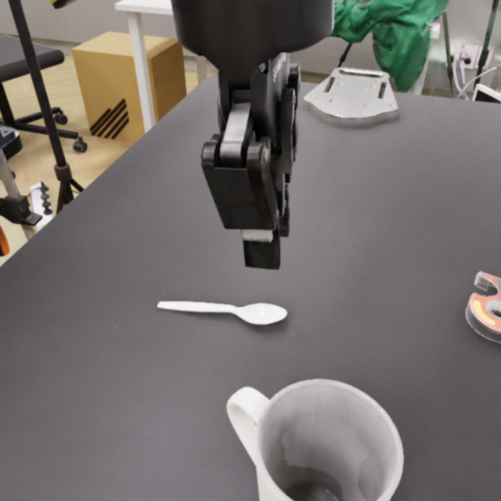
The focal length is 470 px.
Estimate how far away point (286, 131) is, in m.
0.233
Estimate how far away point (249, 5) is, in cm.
18.7
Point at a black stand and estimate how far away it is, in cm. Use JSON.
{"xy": [52, 132], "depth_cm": 116.7}
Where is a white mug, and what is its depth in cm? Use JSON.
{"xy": [304, 455], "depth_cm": 34.8}
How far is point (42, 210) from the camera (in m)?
1.925
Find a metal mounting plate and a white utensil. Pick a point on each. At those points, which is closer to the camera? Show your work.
Metal mounting plate: at (347, 101), depth ≈ 94.4 cm
White utensil: at (278, 314), depth ≈ 50.7 cm
Depths: 50.7 < 94.4
Answer: white utensil
